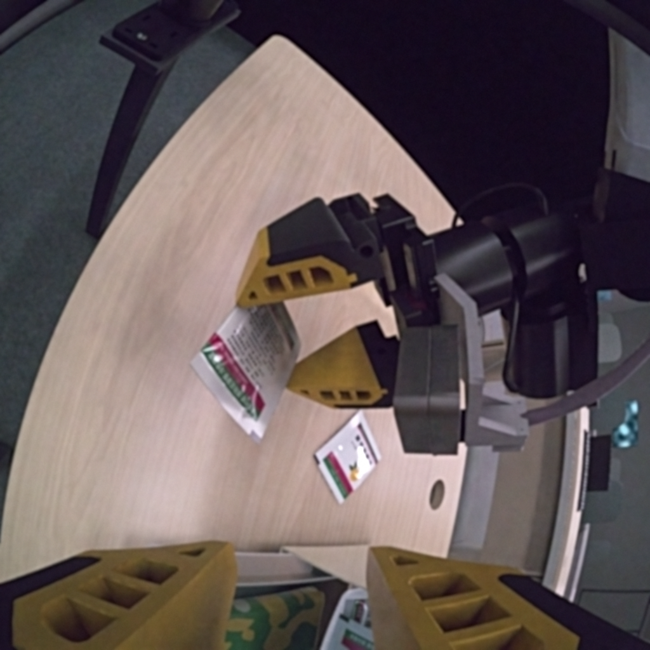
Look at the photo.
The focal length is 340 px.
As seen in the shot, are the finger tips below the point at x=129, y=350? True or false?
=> True.
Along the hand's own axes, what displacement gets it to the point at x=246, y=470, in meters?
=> Move 0.059 m left, 0.080 m down and 0.183 m forward.
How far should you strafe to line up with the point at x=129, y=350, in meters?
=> From here, 0.134 m left.
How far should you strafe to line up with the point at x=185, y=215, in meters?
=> From here, 0.111 m left.
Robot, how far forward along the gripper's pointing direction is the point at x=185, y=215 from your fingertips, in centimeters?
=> It's 20.1 cm.
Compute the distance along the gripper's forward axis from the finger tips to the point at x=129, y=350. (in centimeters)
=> About 14.6 cm along the axis.
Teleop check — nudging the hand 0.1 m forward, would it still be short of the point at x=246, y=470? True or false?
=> True
